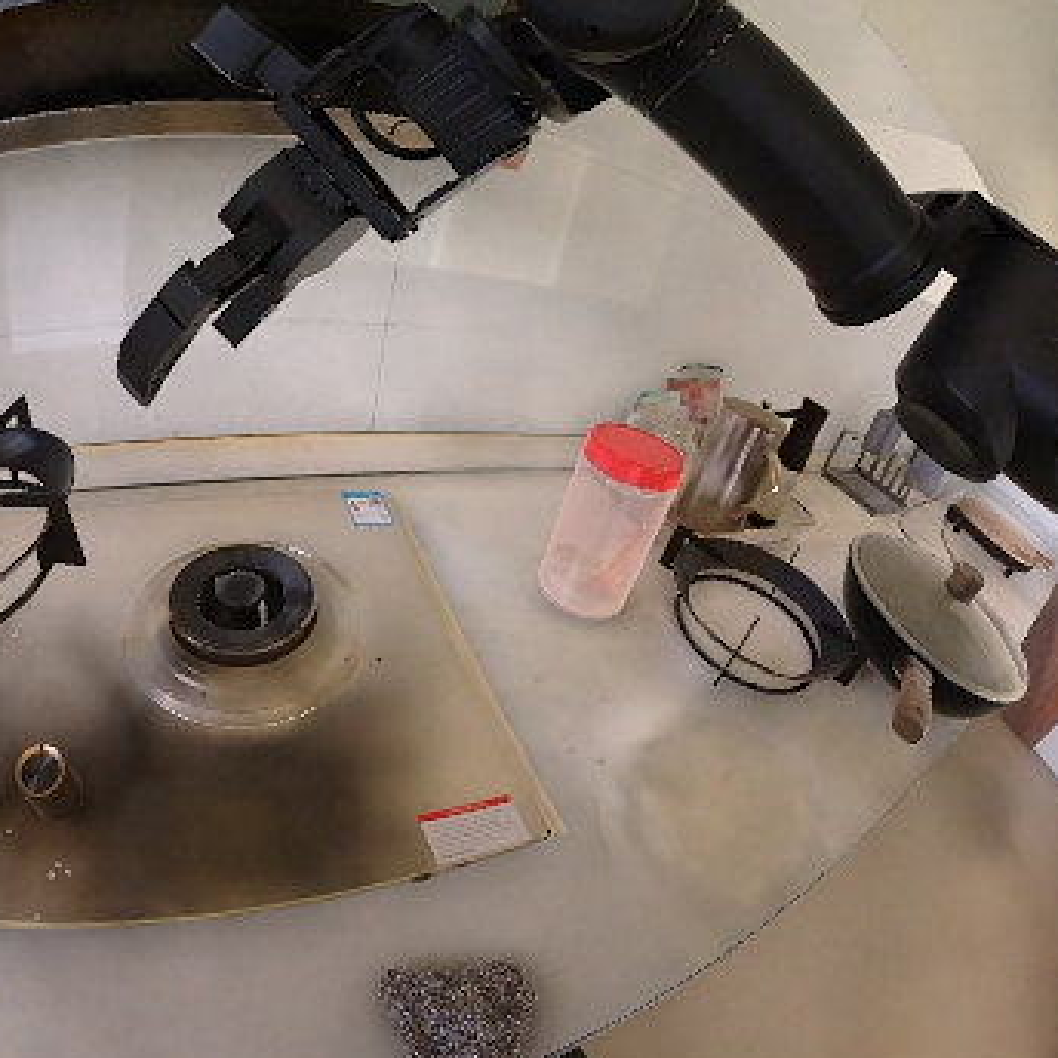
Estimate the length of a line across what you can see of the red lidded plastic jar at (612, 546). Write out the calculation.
Real size ≈ 9.5 cm
Opposite edges: (556, 523), (645, 561)
Size in the image = √((645 − 556)² + (561 − 523)²) = 97 px
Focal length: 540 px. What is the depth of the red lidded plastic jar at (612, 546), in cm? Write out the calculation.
Depth = focal length × real size / size in the image = 540 × 9.5 / 97 = 52.9 cm
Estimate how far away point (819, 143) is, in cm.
16.0
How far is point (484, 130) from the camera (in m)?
0.200
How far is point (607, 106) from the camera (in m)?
0.506
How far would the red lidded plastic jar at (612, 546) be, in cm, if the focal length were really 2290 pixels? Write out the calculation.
Depth = focal length × real size / size in the image = 2290 × 9.5 / 97 = 224.3 cm
